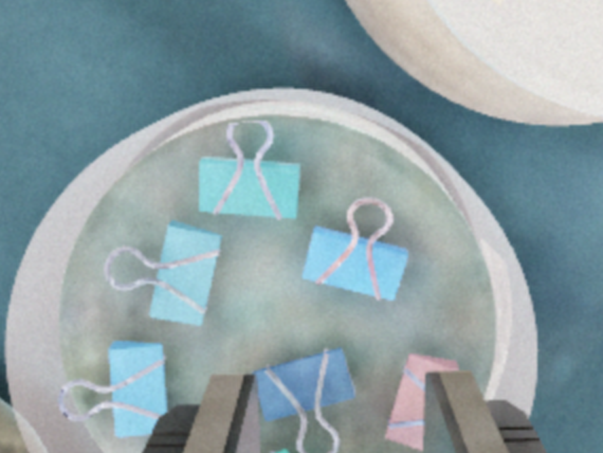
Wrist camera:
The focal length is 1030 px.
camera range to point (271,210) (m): 0.20
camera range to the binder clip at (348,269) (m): 0.20
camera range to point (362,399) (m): 0.21
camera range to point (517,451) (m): 0.14
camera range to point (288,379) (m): 0.21
